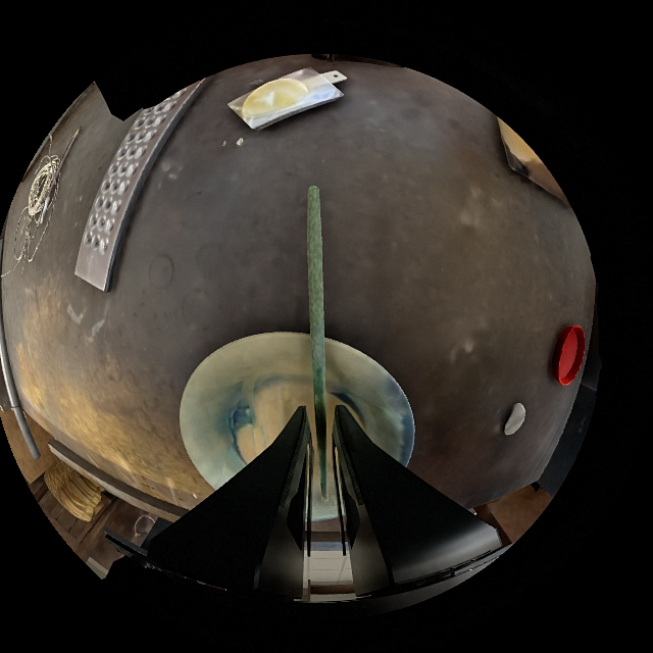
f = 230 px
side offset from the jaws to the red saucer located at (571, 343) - right by 0.22 m
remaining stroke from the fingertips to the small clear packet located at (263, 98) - 0.05 m
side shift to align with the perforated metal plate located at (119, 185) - left by 0.13 m
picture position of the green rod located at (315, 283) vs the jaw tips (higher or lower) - higher
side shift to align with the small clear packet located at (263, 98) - left by 0.03 m
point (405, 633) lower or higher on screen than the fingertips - lower
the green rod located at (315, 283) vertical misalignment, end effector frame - up by 0.06 m
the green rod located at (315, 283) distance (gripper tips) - 0.06 m
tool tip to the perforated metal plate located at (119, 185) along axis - 0.05 m
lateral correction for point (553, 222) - right
